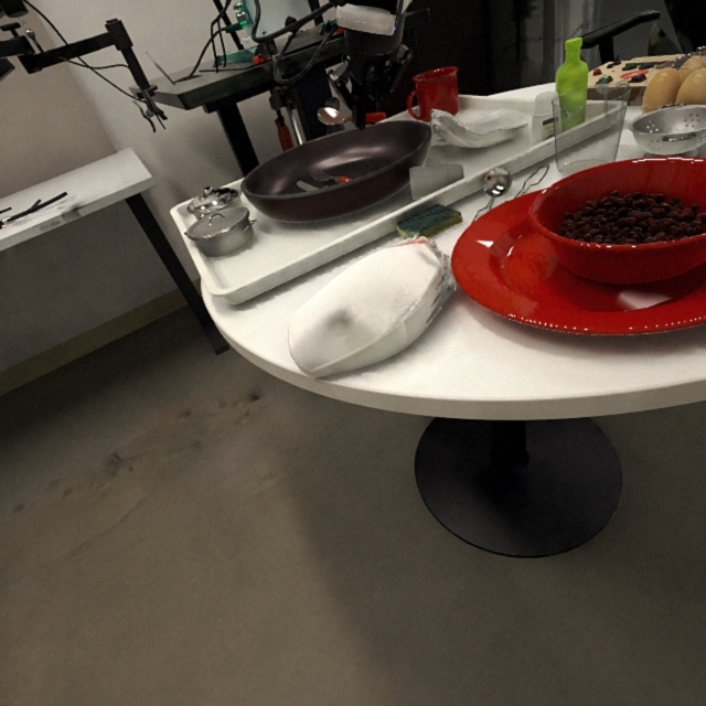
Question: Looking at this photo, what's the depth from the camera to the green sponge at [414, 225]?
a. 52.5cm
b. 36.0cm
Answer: a

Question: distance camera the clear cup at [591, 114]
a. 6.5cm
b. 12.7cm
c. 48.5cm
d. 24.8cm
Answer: c

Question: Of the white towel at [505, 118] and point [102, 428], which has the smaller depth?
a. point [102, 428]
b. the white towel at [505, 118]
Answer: b

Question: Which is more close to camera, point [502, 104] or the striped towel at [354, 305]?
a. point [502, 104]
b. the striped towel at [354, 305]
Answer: b

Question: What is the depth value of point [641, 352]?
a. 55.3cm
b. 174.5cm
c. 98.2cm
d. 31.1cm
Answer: d

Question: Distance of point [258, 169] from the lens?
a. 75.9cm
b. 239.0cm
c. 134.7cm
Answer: a

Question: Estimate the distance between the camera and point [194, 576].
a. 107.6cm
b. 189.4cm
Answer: a

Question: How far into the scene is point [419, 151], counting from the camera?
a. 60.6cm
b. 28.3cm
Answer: a

